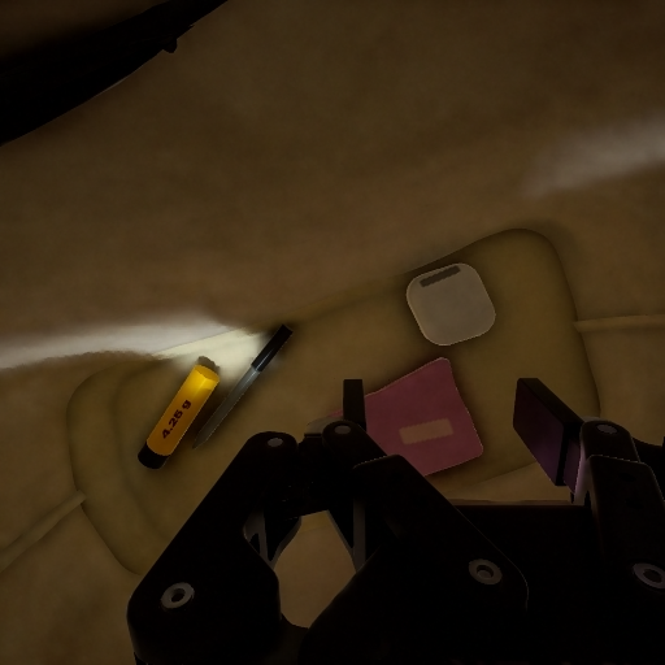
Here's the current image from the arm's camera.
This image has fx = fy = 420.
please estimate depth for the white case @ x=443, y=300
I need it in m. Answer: The white case @ x=443, y=300 appears at a camera distance of 0.22 meters.
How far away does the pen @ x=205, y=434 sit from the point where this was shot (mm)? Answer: The range from the camera to the pen @ x=205, y=434 is 245 millimeters.
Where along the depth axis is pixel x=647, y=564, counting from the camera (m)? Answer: Pixel x=647, y=564 has a depth from the camera of 0.07 meters.
